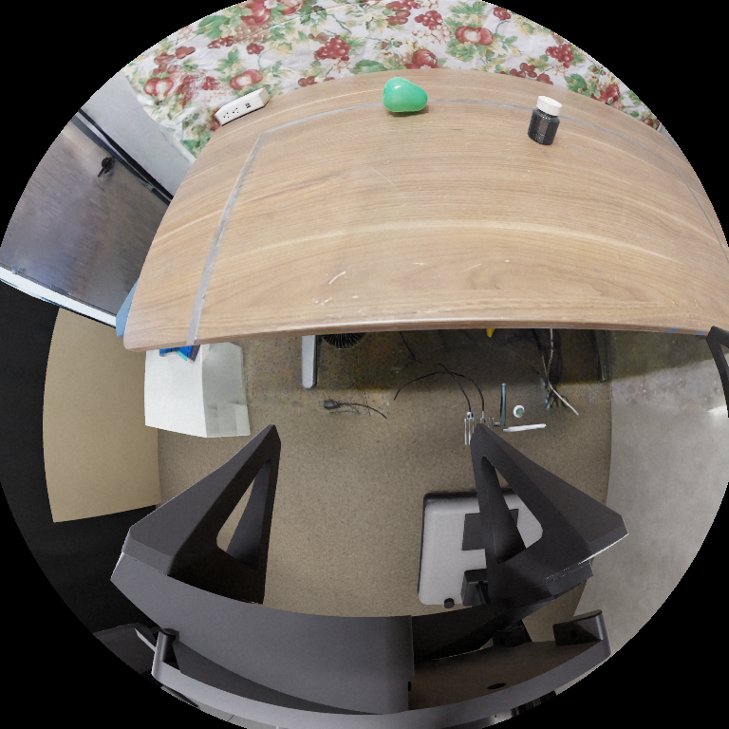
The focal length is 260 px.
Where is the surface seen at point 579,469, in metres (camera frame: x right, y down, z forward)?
(0.975, 0.476, 0.849)

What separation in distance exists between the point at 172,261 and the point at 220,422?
2.720ft

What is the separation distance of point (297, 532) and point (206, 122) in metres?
1.627

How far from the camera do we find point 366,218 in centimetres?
26.5

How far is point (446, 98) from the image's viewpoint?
304 millimetres

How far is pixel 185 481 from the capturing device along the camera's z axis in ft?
3.983

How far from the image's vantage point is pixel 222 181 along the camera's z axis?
0.352 m

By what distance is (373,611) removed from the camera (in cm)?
89.0

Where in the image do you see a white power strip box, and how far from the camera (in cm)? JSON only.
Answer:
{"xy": [253, 99], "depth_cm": 38.5}

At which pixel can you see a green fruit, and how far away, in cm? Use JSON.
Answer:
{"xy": [405, 98], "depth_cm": 26.1}

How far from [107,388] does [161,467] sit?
622 millimetres

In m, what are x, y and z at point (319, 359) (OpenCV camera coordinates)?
(-0.204, -0.024, 1.185)

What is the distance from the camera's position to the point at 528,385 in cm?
98.0

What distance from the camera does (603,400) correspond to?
879 mm

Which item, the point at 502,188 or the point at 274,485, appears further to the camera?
the point at 502,188

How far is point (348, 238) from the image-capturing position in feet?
0.866

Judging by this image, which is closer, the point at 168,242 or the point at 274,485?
the point at 274,485

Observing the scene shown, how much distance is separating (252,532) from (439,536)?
2.977 feet

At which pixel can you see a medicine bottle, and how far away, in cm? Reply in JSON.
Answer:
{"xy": [542, 132], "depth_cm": 22.2}

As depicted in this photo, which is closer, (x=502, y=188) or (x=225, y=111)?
(x=502, y=188)
